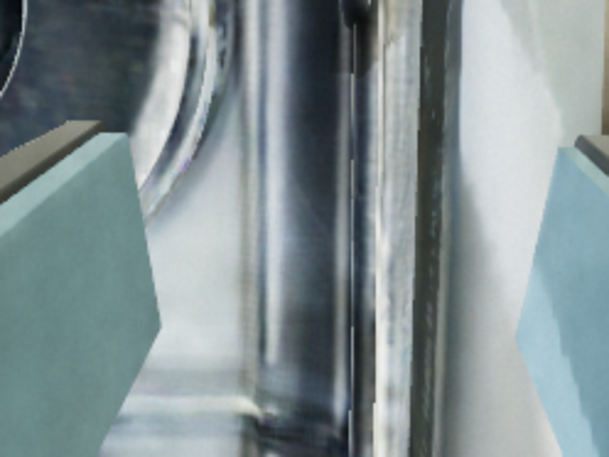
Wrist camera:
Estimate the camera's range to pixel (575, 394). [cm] 5.5cm.
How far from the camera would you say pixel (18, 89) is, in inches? Maybe 5.1in.
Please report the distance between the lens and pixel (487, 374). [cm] Estimated at 13.9cm.
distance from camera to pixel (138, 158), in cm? Maybe 13.5cm.
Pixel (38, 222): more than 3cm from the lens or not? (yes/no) Yes.
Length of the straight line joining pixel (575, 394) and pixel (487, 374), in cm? About 9.0cm apart.
